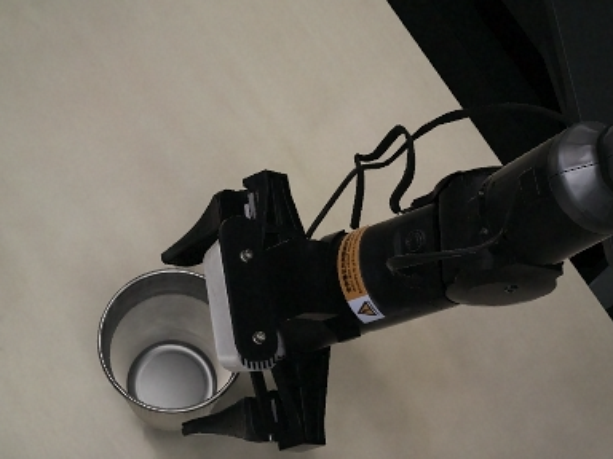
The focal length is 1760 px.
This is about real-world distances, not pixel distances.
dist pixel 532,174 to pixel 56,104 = 18 inches
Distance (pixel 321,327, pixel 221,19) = 13 inches
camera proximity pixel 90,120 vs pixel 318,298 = pixel 318,298
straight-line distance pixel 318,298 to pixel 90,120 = 12 inches
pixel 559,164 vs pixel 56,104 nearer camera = pixel 559,164
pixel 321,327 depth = 39 inches
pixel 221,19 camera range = 49 inches
